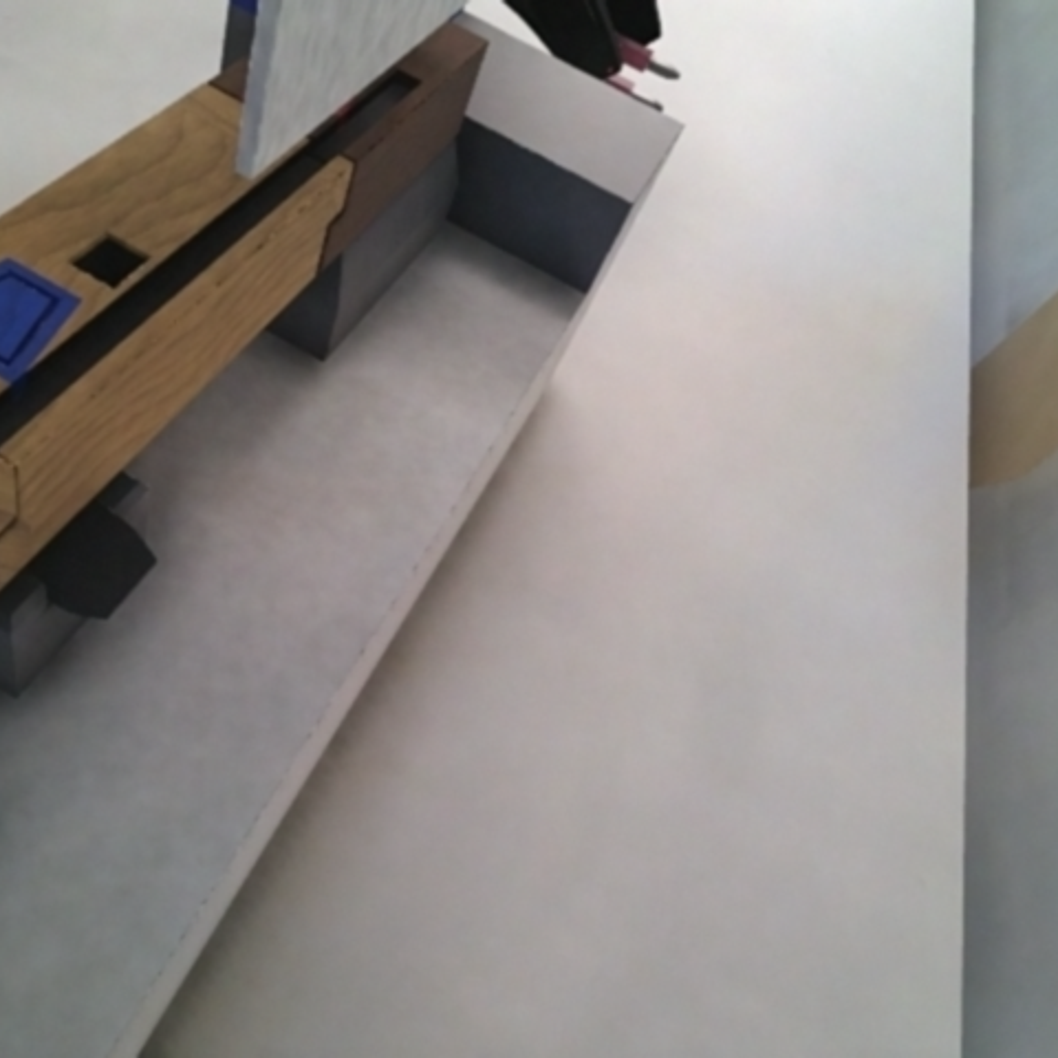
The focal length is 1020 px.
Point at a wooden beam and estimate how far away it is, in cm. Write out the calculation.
Position in the image: (142, 276)
Edges: (33, 194), (191, 400)
Span in pixels = sqrt((191 - 33)^2 + (400 - 194)^2) = 260 px
Physical span: about 4.4 cm
Distance from the camera = focal length * physical span / span in pixels = 1020 * 4.4 / 260 = 17.3 cm
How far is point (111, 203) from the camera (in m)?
0.179
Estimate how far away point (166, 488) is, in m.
0.215
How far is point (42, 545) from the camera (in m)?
0.164
